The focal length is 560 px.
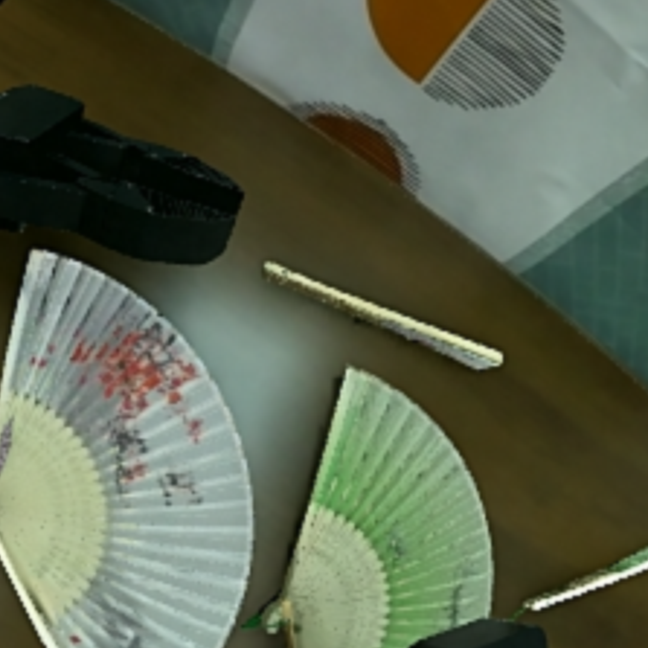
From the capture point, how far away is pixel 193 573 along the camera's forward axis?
14.34 inches

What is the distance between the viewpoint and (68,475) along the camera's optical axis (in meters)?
0.346

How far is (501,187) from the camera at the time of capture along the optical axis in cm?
45.7

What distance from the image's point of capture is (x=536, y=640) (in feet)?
0.555

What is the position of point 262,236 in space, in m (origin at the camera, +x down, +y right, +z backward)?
(-0.072, -0.051, -0.456)

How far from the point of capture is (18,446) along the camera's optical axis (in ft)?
1.109

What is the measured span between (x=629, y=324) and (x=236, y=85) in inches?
17.69

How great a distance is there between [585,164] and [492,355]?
0.176 metres

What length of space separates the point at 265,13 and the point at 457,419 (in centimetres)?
38.8

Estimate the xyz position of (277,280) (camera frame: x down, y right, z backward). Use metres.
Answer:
(-0.035, -0.037, -0.442)

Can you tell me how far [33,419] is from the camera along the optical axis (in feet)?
1.136

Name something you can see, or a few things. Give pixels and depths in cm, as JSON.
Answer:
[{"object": "white folding fan", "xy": [91, 536], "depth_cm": 34.1}, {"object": "green folding fan", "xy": [600, 579], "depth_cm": 44.7}]

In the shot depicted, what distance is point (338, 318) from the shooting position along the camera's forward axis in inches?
18.04

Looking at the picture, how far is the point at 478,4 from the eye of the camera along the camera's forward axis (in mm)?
340
